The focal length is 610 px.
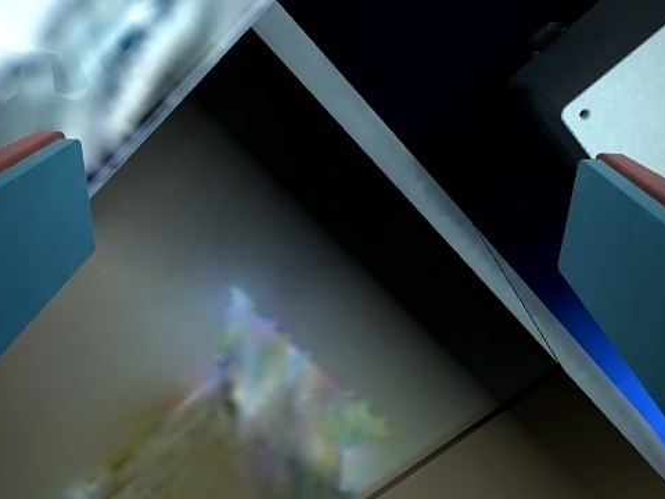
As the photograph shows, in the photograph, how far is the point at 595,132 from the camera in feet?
2.09

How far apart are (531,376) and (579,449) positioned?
0.13m

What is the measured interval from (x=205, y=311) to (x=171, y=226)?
10.1cm

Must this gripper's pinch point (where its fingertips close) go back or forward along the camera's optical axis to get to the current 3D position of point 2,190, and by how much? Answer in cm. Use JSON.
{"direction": "back", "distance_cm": 3.8}

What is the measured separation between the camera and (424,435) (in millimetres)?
736

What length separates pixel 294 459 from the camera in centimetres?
74.6

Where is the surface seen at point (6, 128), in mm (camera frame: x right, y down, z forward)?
(-86, -32, 162)

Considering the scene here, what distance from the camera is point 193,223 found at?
617 millimetres

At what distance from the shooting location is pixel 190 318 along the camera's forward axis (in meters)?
0.66

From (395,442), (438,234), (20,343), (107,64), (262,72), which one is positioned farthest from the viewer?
(395,442)

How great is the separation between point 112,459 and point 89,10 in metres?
0.69

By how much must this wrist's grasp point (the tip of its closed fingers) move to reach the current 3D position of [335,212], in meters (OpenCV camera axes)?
(0.004, -0.024, 0.502)

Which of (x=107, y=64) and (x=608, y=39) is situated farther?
(x=608, y=39)

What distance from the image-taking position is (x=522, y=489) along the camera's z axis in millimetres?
777

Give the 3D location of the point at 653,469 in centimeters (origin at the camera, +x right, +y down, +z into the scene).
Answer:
(40.4, 27.7, 76.8)

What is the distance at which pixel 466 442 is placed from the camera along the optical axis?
0.74m

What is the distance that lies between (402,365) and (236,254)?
0.23 m

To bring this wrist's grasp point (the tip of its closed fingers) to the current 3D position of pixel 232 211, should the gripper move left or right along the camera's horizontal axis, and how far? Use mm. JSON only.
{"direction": "left", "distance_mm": 100}

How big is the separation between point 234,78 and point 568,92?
0.35 metres

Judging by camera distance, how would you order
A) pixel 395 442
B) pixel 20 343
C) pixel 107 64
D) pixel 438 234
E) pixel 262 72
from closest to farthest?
pixel 107 64 → pixel 262 72 → pixel 438 234 → pixel 20 343 → pixel 395 442

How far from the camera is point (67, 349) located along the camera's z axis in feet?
2.21

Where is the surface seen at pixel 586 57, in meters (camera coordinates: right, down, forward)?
(0.281, -0.212, 0.673)

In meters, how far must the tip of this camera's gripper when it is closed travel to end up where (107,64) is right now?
0.08

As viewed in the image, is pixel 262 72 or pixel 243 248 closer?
pixel 262 72

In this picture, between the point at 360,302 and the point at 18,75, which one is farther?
the point at 360,302

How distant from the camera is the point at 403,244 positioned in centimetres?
63.2

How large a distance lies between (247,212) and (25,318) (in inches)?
21.08
